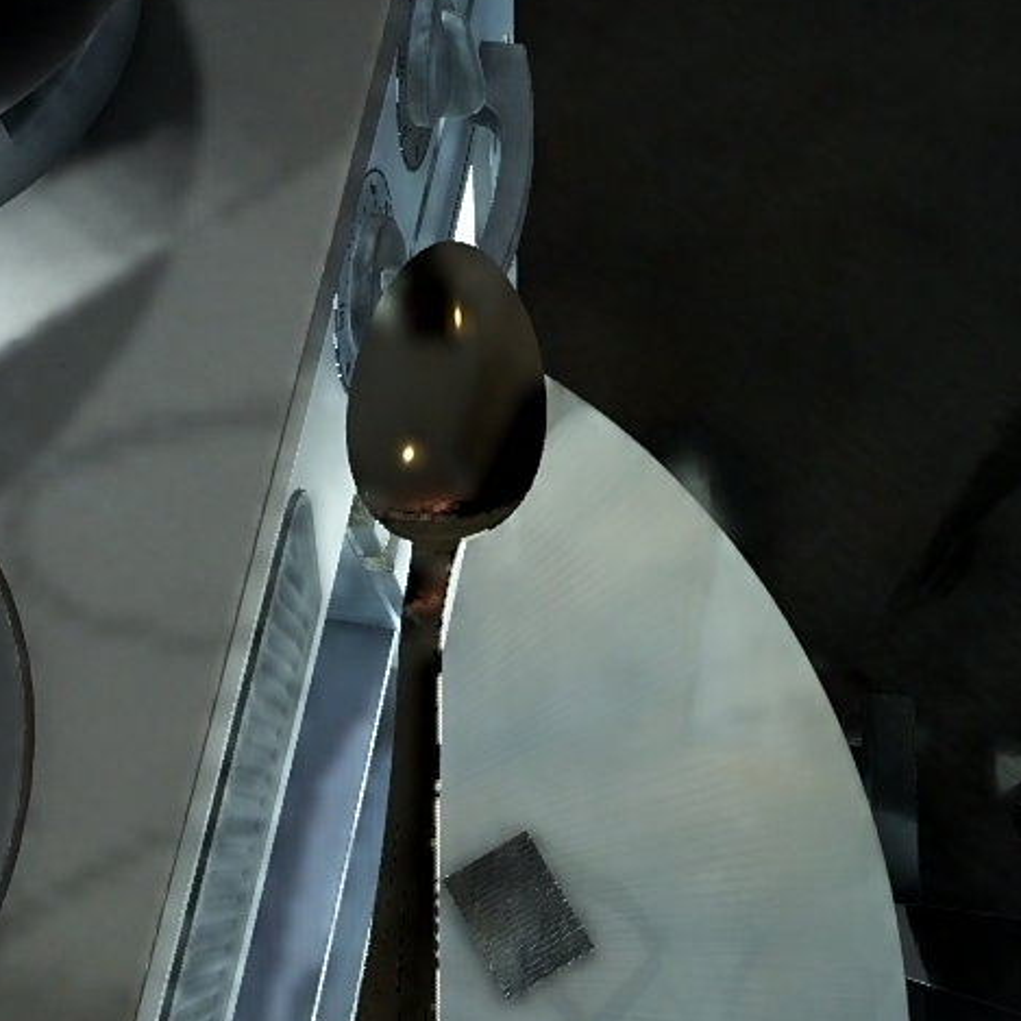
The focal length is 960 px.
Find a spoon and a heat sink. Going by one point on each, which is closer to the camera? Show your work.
Spoon: pixel (464, 366), depth ≈ 15.6 cm
Heat sink: pixel (521, 911), depth ≈ 58.8 cm
Depths: 15.6 < 58.8
Closer: spoon
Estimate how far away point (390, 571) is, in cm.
36.2
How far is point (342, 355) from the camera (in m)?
0.25
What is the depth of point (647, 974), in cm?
58.3
